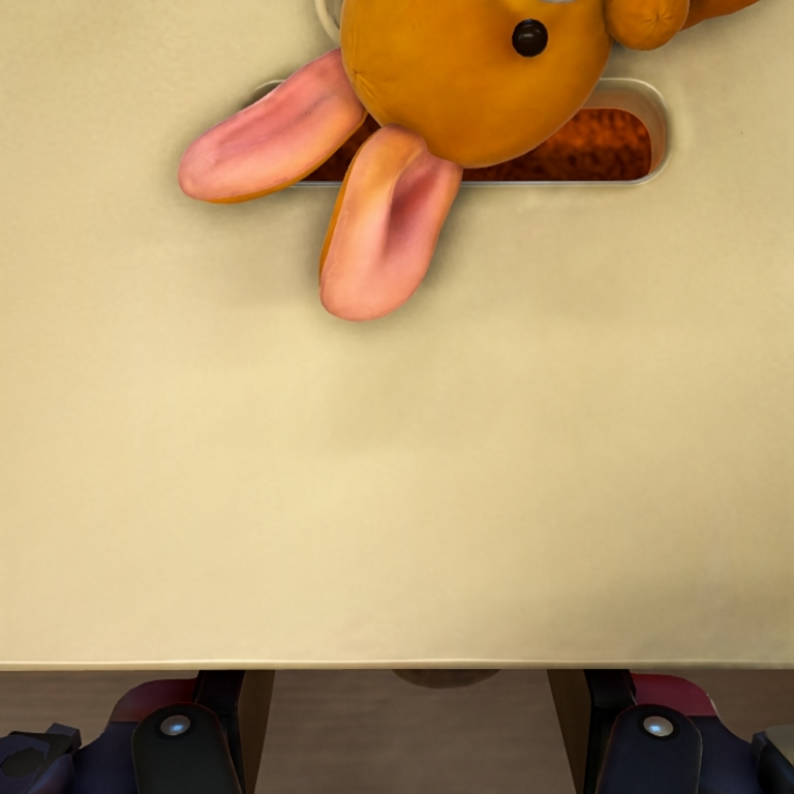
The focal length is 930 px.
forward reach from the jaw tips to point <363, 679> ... 0.040 metres
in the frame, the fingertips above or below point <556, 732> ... above
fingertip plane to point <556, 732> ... 0.035 metres
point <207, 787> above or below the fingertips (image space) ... below
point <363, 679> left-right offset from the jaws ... left: 0.011 metres
